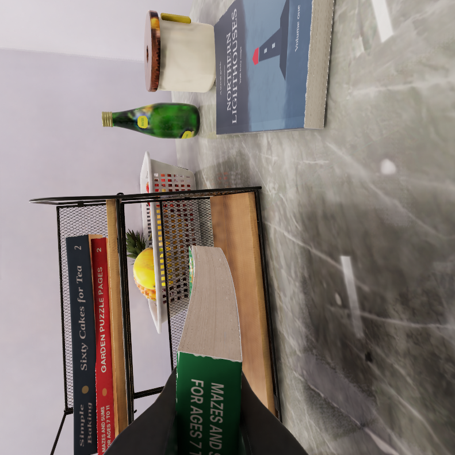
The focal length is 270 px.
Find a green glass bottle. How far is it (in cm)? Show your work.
Location: (165, 124)
Endpoints: (112, 120), (200, 120)
Size in the image = 200 − 112 = 88 px
Actual size ≈ 16.3 cm
Distance from the camera = focal length × actual size ÷ size in the image = 270 × 16.3 ÷ 88 = 50.0 cm
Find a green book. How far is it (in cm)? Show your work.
Location: (209, 394)
Endpoints: (176, 364), (242, 365)
Size in the image = √((242 − 176)² + (365 − 364)²) = 66 px
Actual size ≈ 2.2 cm
Distance from the camera = focal length × actual size ÷ size in the image = 270 × 2.2 ÷ 66 = 9.0 cm
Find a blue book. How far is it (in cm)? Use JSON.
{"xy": [261, 94], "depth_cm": 26.5}
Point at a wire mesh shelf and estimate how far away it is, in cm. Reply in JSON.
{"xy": [227, 226], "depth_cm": 38.1}
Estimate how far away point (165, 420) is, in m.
0.086
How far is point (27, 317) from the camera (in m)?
0.629
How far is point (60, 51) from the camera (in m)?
0.736
